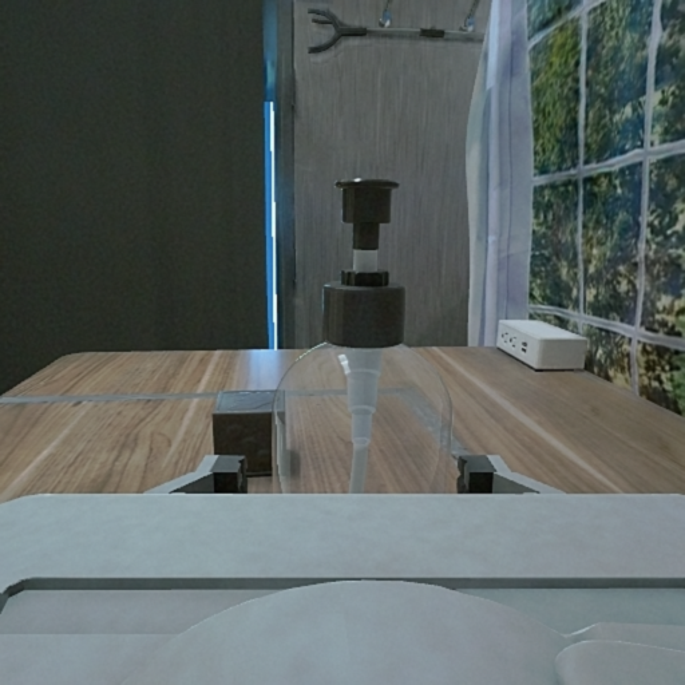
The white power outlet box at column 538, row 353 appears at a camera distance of 70.7 cm.
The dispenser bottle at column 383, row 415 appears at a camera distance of 16.9 cm.
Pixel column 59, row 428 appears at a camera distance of 49.9 cm.
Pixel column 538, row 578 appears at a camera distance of 10.9 cm.
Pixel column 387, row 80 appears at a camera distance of 188.6 cm.
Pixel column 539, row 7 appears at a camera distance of 79.1 cm.
